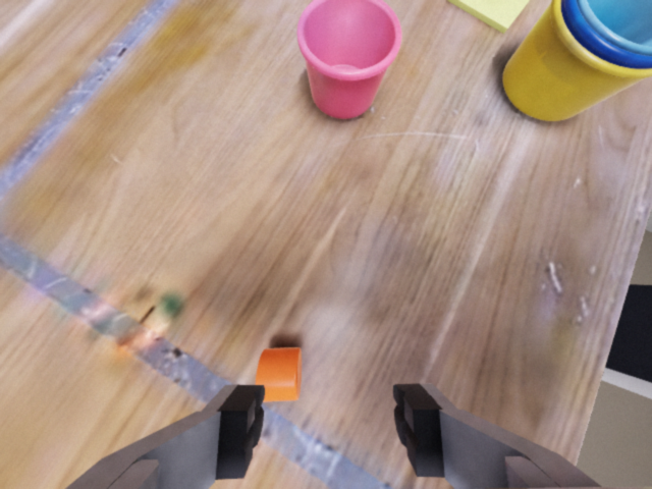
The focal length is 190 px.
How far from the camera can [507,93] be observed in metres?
0.163

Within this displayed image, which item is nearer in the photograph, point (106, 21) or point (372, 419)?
point (372, 419)

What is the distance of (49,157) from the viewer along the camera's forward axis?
0.153 metres

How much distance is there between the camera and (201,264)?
0.142 m

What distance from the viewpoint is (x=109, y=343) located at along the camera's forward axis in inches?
5.21

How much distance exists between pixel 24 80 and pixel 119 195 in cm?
14.4

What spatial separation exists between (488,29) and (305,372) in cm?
34.4

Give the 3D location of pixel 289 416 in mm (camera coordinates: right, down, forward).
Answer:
(-24, 115, 127)

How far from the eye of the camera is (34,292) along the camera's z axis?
0.449 feet

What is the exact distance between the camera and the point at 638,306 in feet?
0.935

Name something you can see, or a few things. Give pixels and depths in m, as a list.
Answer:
- yellow container [544, 68]: 0.136 m
- pink container [350, 48]: 0.154 m
- dark blue container [605, 47]: 0.113 m

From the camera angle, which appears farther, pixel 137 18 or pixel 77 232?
pixel 137 18

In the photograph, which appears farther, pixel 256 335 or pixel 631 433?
pixel 631 433

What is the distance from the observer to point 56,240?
0.143 meters

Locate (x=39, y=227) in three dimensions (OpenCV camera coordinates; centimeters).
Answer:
(-21.9, -1.3, 14.4)

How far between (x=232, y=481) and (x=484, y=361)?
186 mm

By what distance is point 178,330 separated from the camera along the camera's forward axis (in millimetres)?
134

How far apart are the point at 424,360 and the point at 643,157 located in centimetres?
25.6
